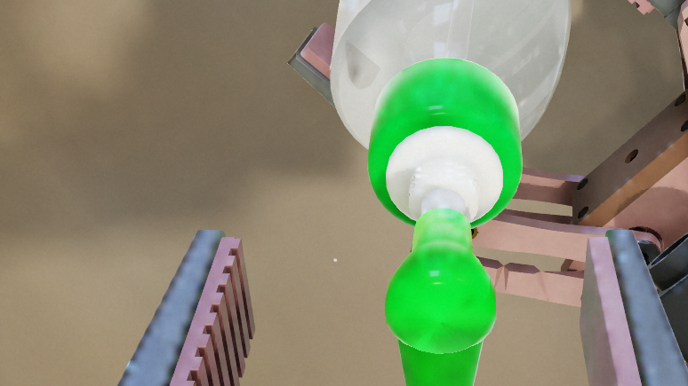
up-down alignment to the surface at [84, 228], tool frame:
15 cm down.
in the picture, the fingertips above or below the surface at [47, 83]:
Below.
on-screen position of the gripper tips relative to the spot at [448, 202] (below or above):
Below.
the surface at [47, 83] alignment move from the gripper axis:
15 cm left; 7 cm down.
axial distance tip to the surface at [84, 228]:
19 cm.
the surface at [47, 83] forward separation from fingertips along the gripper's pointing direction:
19 cm.
